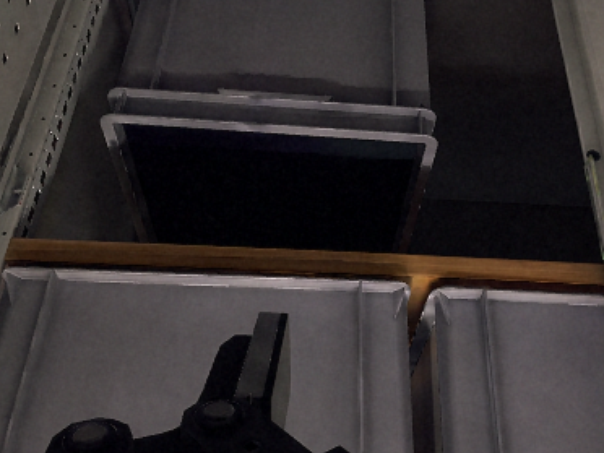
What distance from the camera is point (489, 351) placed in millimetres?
635

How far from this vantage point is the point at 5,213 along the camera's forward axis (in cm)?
72.4

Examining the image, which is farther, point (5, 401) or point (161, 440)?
point (5, 401)

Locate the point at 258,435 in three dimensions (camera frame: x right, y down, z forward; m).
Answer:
(-0.006, 0.031, 0.104)

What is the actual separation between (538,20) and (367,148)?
41.3 centimetres

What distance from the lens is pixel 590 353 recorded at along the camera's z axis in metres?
0.652

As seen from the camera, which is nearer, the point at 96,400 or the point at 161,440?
the point at 161,440

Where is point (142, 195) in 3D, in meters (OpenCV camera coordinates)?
(-0.222, -0.043, 0.988)

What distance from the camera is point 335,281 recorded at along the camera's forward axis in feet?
2.192

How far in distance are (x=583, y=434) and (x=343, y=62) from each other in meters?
0.532

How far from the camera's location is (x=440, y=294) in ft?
2.213

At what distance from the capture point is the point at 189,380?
0.627 m

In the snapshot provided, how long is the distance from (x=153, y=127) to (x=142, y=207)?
0.178 metres

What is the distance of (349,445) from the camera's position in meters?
0.597

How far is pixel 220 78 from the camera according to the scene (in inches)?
34.38

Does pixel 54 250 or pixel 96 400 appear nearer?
pixel 96 400

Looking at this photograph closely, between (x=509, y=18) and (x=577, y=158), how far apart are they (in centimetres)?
39.5
